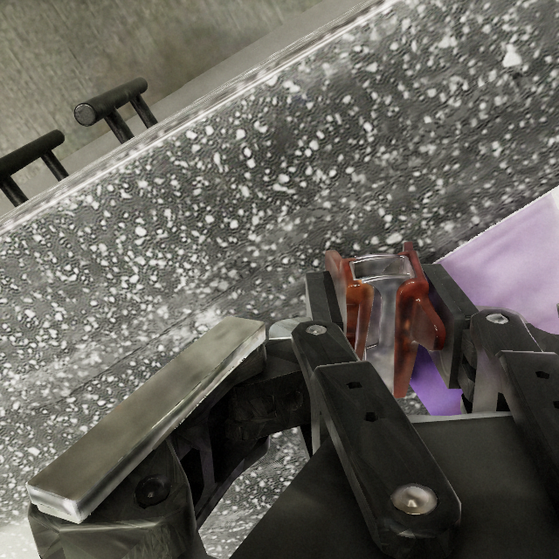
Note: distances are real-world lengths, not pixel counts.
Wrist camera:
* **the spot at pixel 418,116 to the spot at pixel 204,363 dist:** 3.8 inches
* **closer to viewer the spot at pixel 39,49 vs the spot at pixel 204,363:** the spot at pixel 204,363
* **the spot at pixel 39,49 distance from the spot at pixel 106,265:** 36.1 inches
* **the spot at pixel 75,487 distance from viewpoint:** 2.9 inches
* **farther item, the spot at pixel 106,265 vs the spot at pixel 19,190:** the spot at pixel 19,190
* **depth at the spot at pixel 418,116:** 6.1 inches
